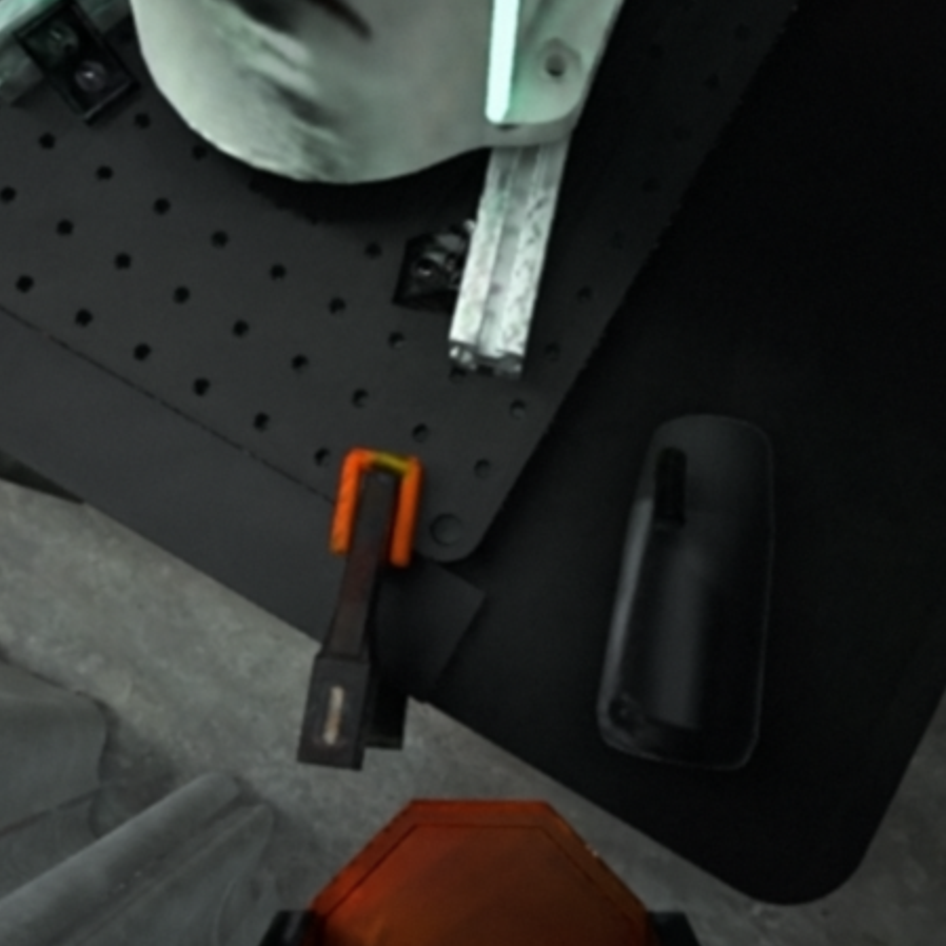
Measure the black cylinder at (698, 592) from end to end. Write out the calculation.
Actual span ~ 11.1 cm
Edges: (670, 762), (727, 417)
Span in the image = sqrt((727 - 670)**2 + (762 - 417)**2) = 350 px
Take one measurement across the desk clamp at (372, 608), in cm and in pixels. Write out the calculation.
Actual span ~ 10.2 cm
Edges: (346, 768), (398, 455)
Span in the image = sqrt((398 - 346)**2 + (768 - 455)**2) = 317 px
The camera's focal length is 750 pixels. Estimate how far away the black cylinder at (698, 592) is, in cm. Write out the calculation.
Distance = focal length * actual span / span in the image = 750 * 11.1 / 350 = 23.8 cm
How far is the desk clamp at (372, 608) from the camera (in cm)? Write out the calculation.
Distance = focal length * actual span / span in the image = 750 * 10.2 / 317 = 24.1 cm
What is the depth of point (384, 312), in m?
0.275
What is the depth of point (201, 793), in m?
0.933
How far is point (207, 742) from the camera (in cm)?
108.2
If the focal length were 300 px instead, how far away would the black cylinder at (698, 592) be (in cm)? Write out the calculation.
Distance = focal length * actual span / span in the image = 300 * 11.1 / 350 = 9.5 cm
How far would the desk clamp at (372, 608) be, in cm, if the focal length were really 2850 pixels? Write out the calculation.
Distance = focal length * actual span / span in the image = 2850 * 10.2 / 317 = 91.7 cm
